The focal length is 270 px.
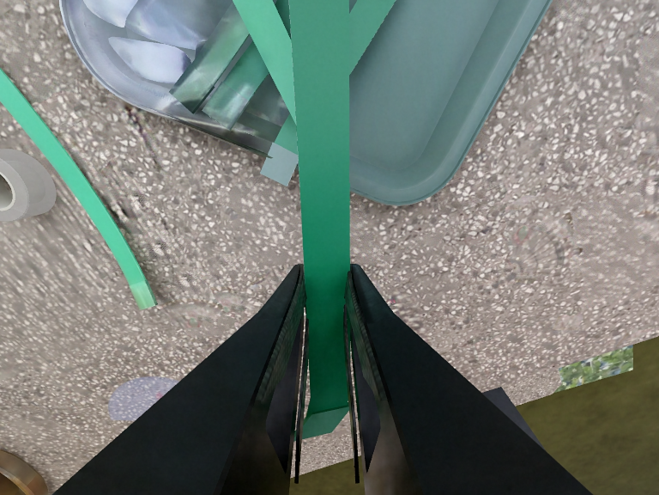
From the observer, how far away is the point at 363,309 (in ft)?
0.23

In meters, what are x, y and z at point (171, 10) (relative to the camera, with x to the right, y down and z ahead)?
(-0.076, -0.114, 0.130)

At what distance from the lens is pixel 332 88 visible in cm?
7.7

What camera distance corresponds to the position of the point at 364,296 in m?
0.08

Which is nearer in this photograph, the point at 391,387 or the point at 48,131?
the point at 391,387

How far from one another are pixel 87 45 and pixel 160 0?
0.04 m

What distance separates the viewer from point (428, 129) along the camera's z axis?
0.525 feet

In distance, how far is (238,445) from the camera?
0.119 feet

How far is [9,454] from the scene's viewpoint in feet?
0.88

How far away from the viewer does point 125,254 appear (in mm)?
182

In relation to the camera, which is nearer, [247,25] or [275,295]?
[275,295]

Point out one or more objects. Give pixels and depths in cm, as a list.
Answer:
- light green strip (102, 219): 17.8 cm

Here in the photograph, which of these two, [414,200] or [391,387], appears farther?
[414,200]

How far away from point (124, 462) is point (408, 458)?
3.6cm

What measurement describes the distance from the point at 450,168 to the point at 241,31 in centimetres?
12.9

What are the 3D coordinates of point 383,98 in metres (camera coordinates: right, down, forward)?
(0.031, -0.085, 0.154)

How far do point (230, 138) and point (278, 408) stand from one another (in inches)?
5.16

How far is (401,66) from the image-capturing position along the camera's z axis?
148 millimetres
